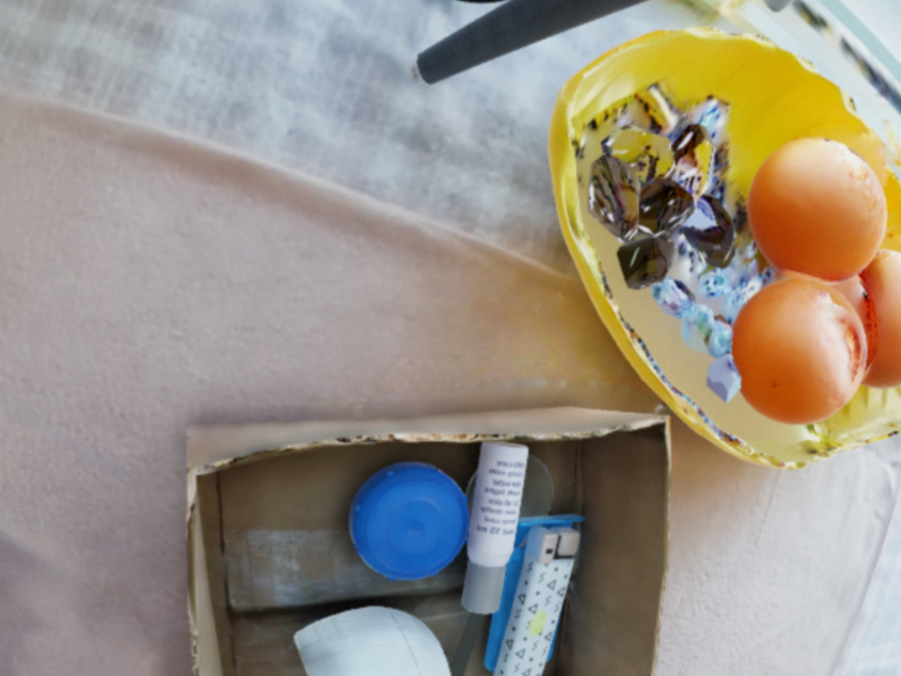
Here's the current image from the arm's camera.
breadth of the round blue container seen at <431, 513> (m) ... 0.049
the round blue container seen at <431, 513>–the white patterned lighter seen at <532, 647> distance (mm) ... 83
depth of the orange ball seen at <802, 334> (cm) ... 23.5
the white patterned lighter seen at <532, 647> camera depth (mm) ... 252
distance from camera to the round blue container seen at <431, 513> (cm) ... 24.3
